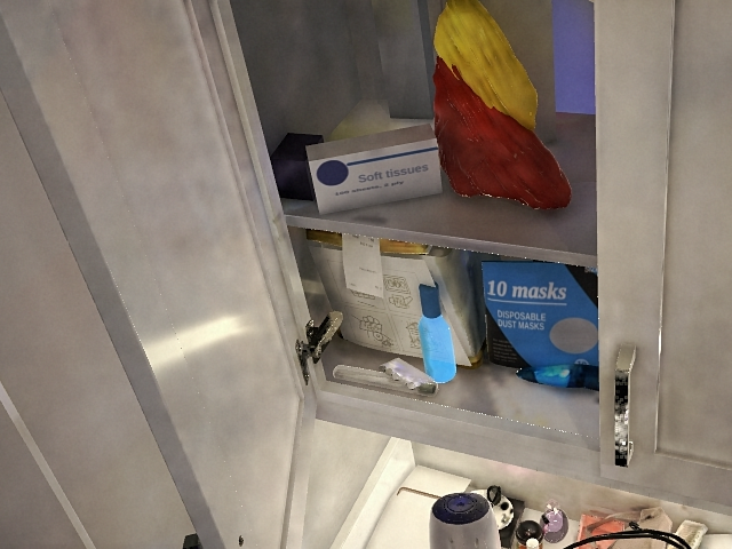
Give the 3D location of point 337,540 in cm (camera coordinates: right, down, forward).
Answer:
(-4.4, 41.9, 144.3)

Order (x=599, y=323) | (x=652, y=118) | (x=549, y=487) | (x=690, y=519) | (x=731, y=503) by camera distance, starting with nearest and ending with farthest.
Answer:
1. (x=652, y=118)
2. (x=599, y=323)
3. (x=731, y=503)
4. (x=690, y=519)
5. (x=549, y=487)

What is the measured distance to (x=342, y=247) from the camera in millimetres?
1082

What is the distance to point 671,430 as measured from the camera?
3.038 feet

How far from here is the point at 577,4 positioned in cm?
102.5

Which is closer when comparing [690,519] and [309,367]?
[309,367]

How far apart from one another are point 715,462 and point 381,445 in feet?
2.38

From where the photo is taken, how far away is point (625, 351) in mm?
866

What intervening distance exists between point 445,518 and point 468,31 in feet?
1.83

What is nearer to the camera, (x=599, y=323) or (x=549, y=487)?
(x=599, y=323)

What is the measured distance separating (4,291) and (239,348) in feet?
0.70

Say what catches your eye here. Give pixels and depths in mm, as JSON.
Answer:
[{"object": "blue bottle", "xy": [436, 357], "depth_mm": 1101}, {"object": "cabinet door", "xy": [149, 240], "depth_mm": 657}]

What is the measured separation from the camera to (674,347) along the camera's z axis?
858 mm

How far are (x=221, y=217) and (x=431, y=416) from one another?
39.6 cm

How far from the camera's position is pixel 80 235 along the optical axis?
55.1 cm

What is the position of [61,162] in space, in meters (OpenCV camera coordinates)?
(-0.172, -0.063, 0.520)

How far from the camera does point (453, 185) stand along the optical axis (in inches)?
39.28

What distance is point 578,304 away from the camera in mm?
1043
